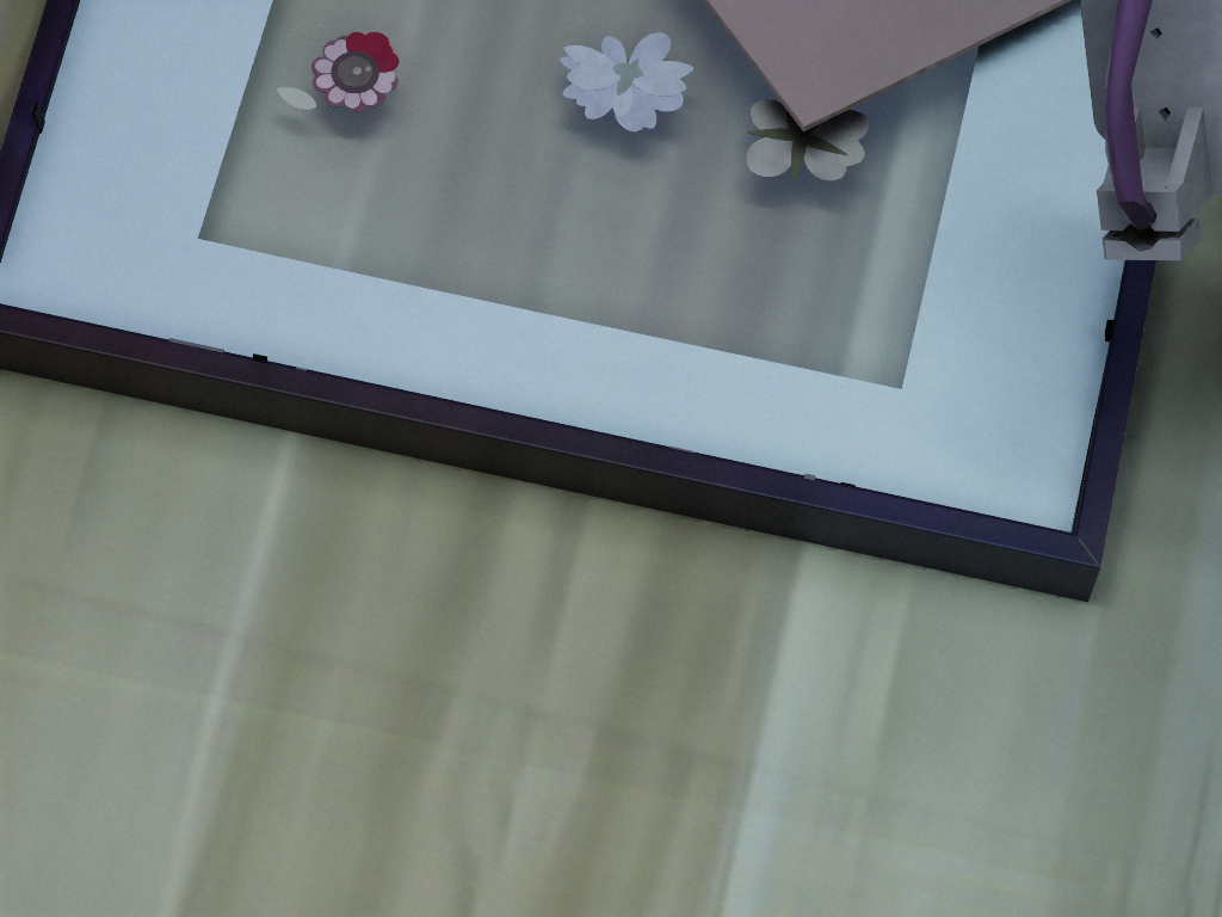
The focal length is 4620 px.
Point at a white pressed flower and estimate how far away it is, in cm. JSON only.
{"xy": [605, 72], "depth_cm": 127.7}
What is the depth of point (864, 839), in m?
1.21
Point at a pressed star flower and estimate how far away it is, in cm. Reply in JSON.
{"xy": [775, 127], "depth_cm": 127.3}
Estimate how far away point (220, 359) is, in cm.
123.1
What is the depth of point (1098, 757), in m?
1.22
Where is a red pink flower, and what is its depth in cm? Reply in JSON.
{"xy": [360, 65], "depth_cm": 127.4}
